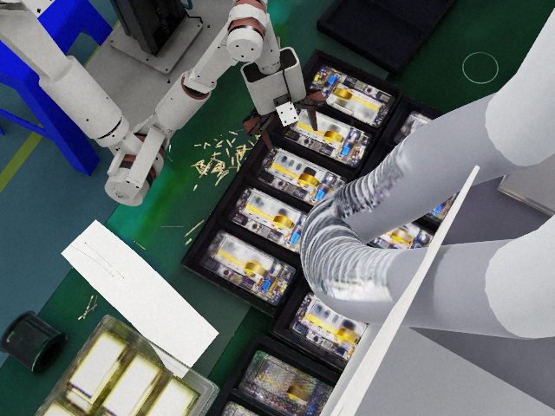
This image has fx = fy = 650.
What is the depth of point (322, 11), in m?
1.315
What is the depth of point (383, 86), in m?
1.227
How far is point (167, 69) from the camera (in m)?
1.647
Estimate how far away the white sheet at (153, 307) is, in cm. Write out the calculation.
Actual span ≈ 31.5 cm
Edge pixels: (79, 235), (201, 354)
Apparent span = √((201 − 79)² + (354 − 235)²) = 170 px
Depth = focal length × actual span / apparent span = 650 × 31.5 / 170 = 120.4 cm
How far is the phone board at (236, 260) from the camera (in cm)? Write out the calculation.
Actual span ≈ 15.7 cm
Edge pixels: (209, 246), (286, 288)
Apparent span = √((286 − 209)² + (288 − 246)²) = 88 px
Depth = focal length × actual span / apparent span = 650 × 15.7 / 88 = 116.0 cm
